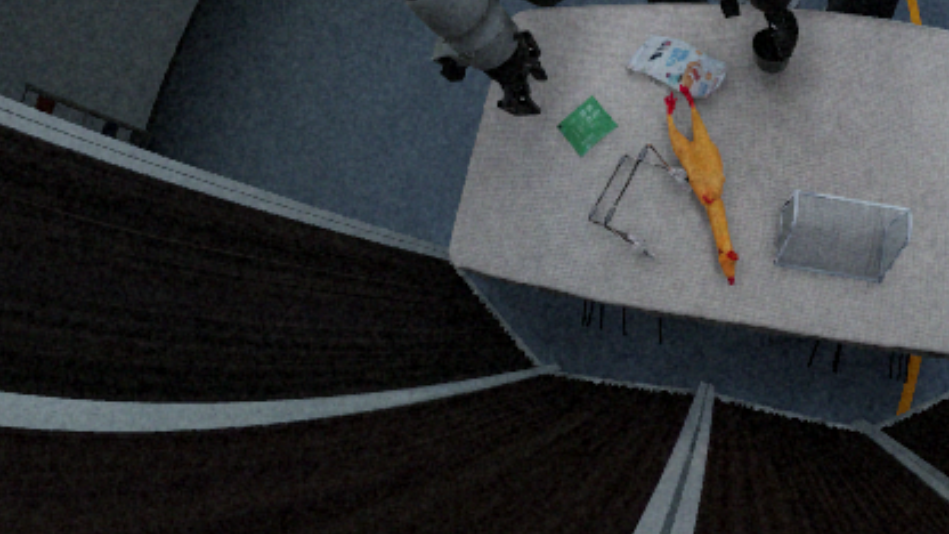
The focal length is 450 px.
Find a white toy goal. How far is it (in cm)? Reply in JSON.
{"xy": [838, 229], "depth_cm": 52.7}
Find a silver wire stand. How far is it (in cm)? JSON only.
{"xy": [642, 245], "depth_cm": 73.2}
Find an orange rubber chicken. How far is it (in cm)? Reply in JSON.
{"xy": [708, 156], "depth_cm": 69.2}
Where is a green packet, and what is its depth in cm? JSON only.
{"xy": [587, 133], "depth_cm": 86.5}
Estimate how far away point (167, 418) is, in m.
0.39
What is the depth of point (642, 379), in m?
1.37
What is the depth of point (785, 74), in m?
0.71
